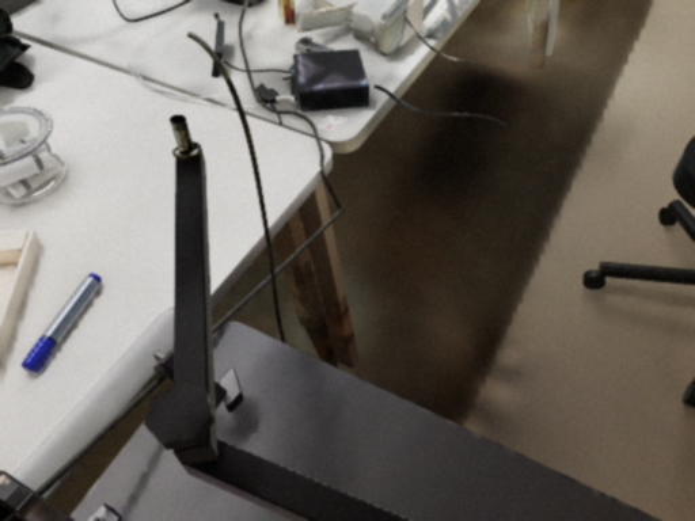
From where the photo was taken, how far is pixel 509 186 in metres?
1.815

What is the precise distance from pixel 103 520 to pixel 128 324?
232mm

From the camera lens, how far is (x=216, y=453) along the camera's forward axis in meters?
0.314

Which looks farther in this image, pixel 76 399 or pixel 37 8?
pixel 37 8

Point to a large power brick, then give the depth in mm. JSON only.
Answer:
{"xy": [322, 90], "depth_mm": 864}

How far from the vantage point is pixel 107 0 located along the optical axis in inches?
45.11

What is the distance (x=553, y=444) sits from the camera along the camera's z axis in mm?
1275

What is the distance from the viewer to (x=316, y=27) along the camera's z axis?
3.282 ft

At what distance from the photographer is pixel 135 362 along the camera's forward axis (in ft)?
2.022

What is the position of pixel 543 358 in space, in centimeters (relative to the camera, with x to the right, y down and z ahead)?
(48.8, 24.5, 141.4)

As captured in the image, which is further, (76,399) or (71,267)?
(71,267)

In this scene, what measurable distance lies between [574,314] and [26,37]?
139.7 centimetres

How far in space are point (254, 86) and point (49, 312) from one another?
489 millimetres

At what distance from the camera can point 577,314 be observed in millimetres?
1497

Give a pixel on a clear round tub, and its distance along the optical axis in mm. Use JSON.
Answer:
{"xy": [29, 172], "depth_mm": 743}

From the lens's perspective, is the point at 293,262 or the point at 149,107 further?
the point at 293,262

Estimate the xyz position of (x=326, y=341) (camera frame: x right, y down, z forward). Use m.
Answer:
(-0.045, 0.172, 1.211)

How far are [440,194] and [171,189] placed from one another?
1153 mm

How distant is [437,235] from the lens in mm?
1687
